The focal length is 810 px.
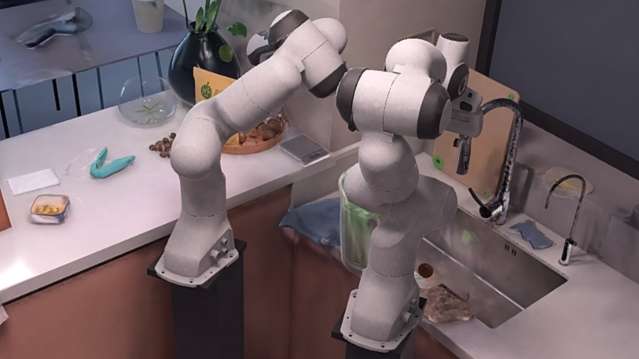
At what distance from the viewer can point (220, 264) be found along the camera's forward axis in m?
2.060

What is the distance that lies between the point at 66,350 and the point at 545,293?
1379 mm

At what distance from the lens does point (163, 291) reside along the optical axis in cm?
235.6

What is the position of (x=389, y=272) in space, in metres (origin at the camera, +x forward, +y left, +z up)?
(1.840, -0.160, -0.211)

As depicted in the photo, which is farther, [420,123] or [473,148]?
[473,148]

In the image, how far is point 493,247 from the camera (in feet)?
8.301

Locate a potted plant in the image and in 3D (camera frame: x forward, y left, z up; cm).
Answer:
(180, 68), at (263.9, 44.8, 35.8)

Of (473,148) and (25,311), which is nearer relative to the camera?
(25,311)

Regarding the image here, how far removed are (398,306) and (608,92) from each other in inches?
43.31

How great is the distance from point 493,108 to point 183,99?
3.415 feet

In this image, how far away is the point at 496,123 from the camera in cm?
250.9

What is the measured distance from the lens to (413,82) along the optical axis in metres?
1.471

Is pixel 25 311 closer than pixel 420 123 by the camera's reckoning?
No

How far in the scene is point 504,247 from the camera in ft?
8.175

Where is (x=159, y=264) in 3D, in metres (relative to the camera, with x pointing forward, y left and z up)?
(2.052, 0.400, -0.212)

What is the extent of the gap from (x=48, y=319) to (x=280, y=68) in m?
0.930

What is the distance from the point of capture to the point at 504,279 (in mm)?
2536

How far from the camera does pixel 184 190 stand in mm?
1975
